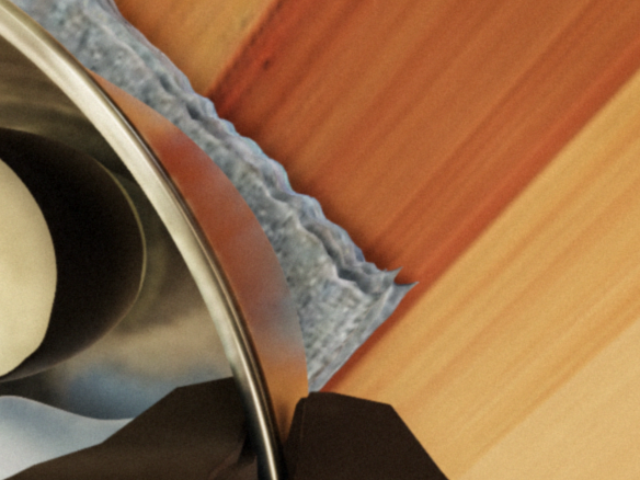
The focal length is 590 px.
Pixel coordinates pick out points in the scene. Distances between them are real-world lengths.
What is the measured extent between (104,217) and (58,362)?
2.2 centimetres

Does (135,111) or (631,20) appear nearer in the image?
(135,111)

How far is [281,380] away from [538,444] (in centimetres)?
7.1

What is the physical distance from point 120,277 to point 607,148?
8.4 cm

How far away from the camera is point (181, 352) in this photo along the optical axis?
0.326 feet

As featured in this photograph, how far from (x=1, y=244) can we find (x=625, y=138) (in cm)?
9.7

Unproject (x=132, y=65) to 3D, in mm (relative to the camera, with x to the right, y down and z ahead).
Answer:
(-35, -32, 109)

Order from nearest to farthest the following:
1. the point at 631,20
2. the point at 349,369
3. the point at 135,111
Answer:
the point at 135,111 → the point at 631,20 → the point at 349,369

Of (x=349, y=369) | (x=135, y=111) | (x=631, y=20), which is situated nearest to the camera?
(x=135, y=111)

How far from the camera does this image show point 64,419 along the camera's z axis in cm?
9.3

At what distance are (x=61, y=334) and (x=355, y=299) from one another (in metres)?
0.05

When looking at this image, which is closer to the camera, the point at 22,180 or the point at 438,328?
the point at 22,180

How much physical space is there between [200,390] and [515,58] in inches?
3.13

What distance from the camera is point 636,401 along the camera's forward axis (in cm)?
10.7

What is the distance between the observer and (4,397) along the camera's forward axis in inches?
3.73

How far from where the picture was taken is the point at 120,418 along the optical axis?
0.342 ft

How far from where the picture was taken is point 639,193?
10.3 cm

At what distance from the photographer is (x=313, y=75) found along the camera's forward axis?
11.3cm

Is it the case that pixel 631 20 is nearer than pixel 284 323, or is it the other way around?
pixel 284 323

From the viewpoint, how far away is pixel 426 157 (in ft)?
0.36

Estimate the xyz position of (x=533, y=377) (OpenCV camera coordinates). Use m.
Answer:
(0.040, 0.026, 0.111)

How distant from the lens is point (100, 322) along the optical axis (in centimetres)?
8.6

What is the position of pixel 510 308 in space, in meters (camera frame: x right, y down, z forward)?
(0.036, 0.013, 0.110)
